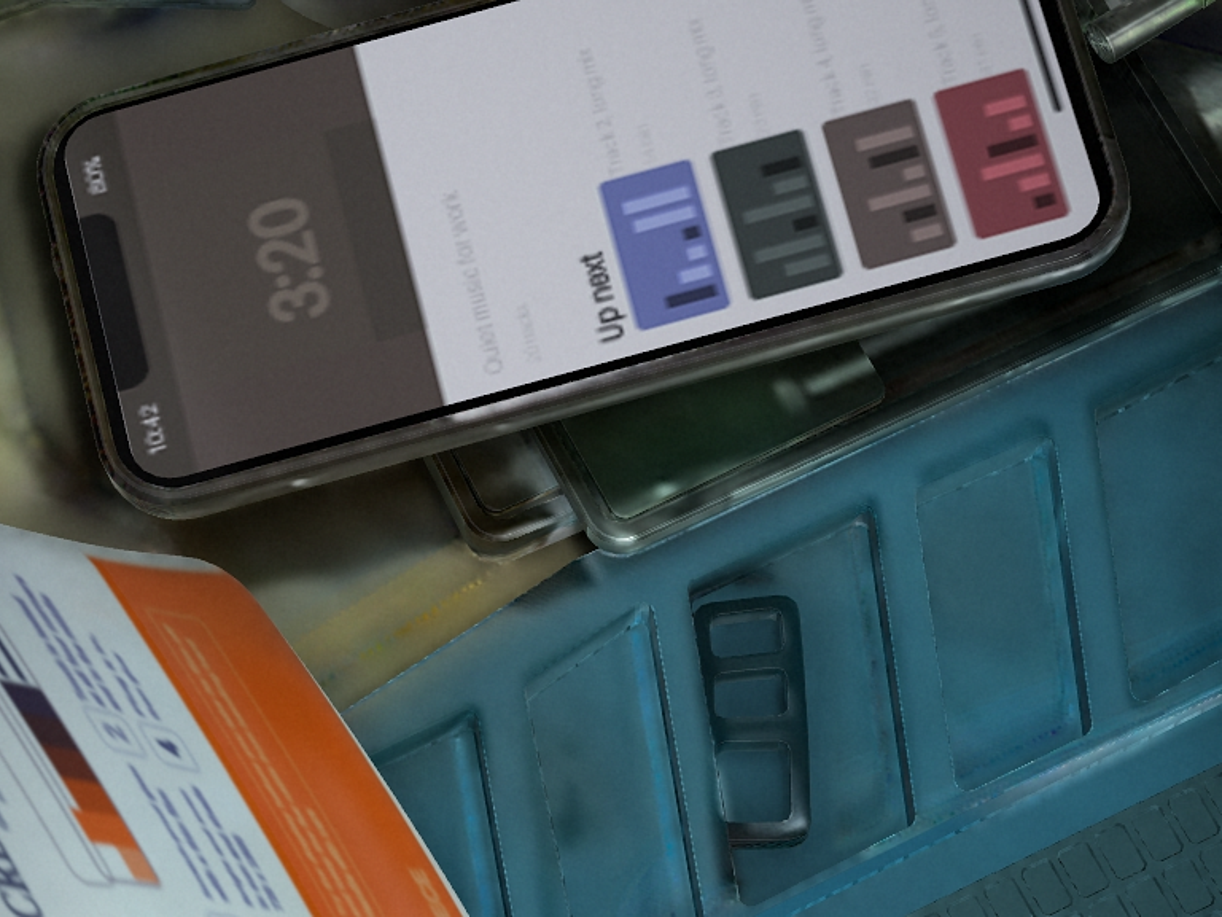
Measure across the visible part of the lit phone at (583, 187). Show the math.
Actual size ≈ 14.0 cm
Endpoints: (70, 326), (1088, 51)
Apparent size = √((1088 - 70)² + (326 - 51)²) = 1054 px
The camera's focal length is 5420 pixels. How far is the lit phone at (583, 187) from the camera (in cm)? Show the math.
Distance = focal length × actual size / apparent size = 5420 × 14.0 / 1054 = 72.0 cm
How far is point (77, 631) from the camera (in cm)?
64.4
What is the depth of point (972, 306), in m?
0.71
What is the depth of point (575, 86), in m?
0.72
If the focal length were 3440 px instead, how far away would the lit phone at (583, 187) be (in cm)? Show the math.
Distance = focal length × actual size / apparent size = 3440 × 14.0 / 1054 = 45.7 cm
